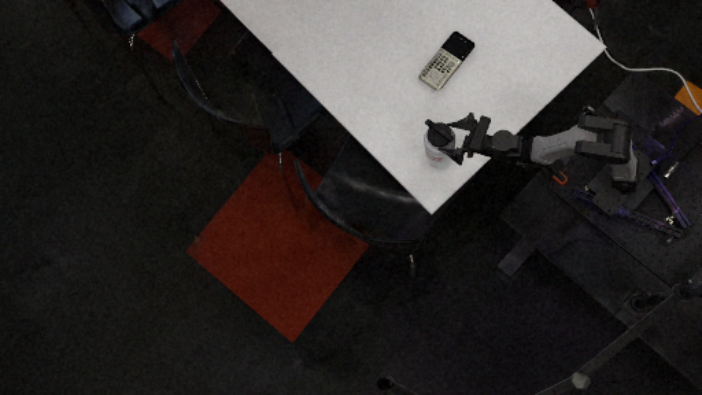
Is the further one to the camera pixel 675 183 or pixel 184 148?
pixel 184 148

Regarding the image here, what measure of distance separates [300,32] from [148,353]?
1497 millimetres

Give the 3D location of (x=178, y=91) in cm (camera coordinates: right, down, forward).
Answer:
(-77.7, -48.0, 314.1)

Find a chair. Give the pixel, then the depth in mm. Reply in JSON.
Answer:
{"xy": [252, 106], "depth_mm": 2585}

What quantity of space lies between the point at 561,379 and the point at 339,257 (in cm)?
99.1

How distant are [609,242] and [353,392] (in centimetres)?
125.5

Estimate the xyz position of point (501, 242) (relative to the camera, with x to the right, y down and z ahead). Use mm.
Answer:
(607, 180, 2810)

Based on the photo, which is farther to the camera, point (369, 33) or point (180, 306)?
point (180, 306)

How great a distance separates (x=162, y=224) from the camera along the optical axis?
3.017 metres

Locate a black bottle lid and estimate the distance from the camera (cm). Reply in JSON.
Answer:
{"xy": [439, 132], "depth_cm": 189.9}

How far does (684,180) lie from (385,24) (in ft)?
3.389

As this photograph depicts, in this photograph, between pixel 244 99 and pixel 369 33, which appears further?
pixel 244 99

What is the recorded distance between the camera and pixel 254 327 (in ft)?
9.416

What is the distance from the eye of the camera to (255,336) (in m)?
2.861

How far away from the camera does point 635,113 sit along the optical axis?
2.038 metres

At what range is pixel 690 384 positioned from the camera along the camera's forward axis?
260.7cm

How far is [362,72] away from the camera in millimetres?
2269

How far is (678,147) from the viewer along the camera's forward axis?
2.001 m

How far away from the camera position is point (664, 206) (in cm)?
195.8
